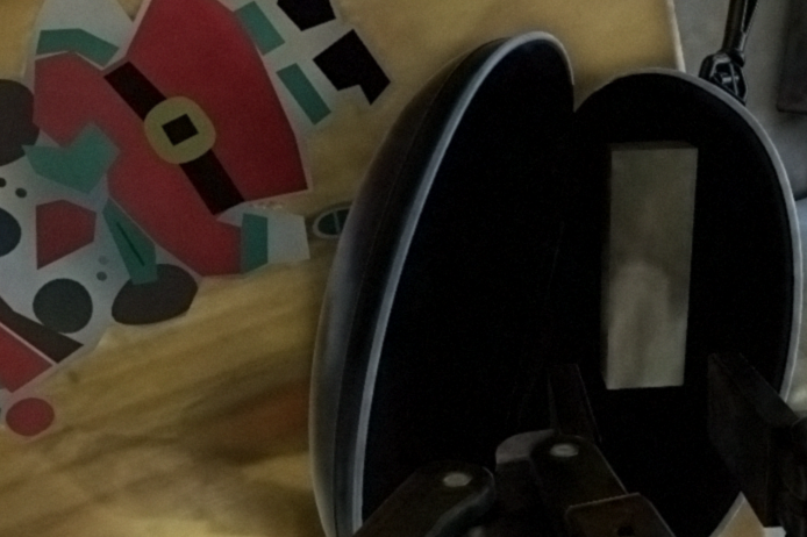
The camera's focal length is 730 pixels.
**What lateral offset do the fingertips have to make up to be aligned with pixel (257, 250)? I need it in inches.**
4.0 inches left, approximately.

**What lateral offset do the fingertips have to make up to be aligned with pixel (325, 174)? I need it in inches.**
3.2 inches left, approximately.

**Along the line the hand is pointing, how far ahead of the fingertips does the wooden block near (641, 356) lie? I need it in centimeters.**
5.8 centimeters from the fingertips.

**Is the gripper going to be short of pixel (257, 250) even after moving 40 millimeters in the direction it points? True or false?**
True.

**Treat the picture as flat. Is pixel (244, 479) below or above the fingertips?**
In the picture, pixel (244, 479) is below the fingertips.

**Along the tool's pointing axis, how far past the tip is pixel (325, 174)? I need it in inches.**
Looks like 2.3 inches.

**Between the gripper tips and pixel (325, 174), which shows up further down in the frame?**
The gripper tips are further down in the frame.

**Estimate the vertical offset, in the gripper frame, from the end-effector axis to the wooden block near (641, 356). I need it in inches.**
Move 0.5 inches down.

